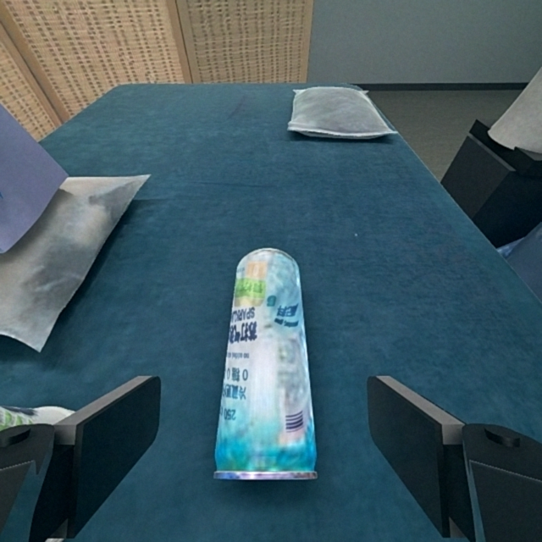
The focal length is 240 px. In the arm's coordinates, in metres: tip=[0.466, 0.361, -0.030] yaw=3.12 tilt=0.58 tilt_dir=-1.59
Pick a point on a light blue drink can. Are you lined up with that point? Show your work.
Light blue drink can: pixel (277, 445)
Spot straight below the gripper: (265, 418)
Offset right in the image ~ 0.005 m
Offset up in the image ~ -0.010 m
Image right, in the arm's axes = (cos(yaw), sin(yaw)) = (cos(3.12), sin(3.12)) = (-1.000, 0.022)
Image up, in the arm's axes = (-sin(yaw), cos(yaw)) = (-0.022, -1.000)
Move = offset right * image right + offset up * image up = 0.005 * (-1.000, 0.022) + (-0.010) * (-0.022, -1.000) = (-0.005, 0.010) m
New position = tip + move = (0.466, 0.361) + (-0.005, 0.010) = (0.461, 0.371) m
Length of the move = sqrt((-0.005)**2 + 0.010**2) = 0.011 m
Lined up (within 0.02 m)? 0.011 < 0.02, so yes
